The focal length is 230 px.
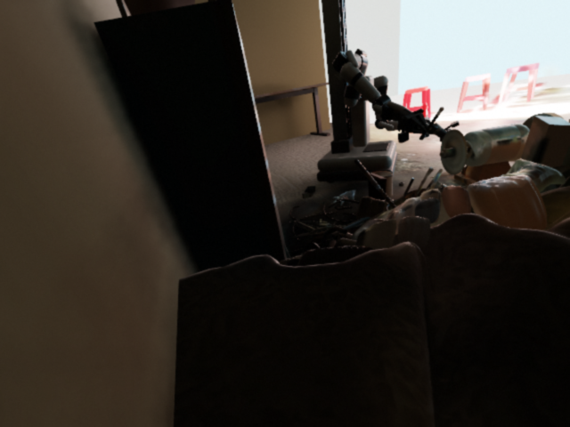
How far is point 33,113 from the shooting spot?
0.183 m

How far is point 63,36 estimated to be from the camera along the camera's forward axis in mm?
297

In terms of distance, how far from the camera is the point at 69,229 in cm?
17.8

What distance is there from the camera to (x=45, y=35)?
24.9 cm

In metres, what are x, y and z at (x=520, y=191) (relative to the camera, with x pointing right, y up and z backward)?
(0.510, 0.047, -0.506)

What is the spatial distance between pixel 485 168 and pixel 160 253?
1250mm

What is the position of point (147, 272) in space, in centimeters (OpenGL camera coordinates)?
(-18.0, -7.7, -30.5)

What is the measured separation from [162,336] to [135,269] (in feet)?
0.289

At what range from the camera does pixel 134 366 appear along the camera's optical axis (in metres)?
0.203

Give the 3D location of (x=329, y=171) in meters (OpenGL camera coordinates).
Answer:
(0.301, 0.289, -1.598)

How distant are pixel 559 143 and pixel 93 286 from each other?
105.0 cm

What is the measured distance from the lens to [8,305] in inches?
4.47

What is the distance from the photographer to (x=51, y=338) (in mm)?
131

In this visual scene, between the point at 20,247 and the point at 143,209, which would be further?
the point at 143,209

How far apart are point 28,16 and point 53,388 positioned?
0.326 metres

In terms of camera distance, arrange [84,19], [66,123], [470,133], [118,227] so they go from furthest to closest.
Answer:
1. [470,133]
2. [84,19]
3. [118,227]
4. [66,123]

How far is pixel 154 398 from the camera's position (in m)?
0.217

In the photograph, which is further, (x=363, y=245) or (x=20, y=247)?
(x=363, y=245)

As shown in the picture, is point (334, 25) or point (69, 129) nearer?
point (69, 129)

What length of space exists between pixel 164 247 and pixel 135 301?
194 mm

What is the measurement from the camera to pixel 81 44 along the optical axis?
35.5 cm

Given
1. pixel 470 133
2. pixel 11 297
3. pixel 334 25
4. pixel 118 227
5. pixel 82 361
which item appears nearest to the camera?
pixel 11 297

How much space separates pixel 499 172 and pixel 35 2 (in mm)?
1385
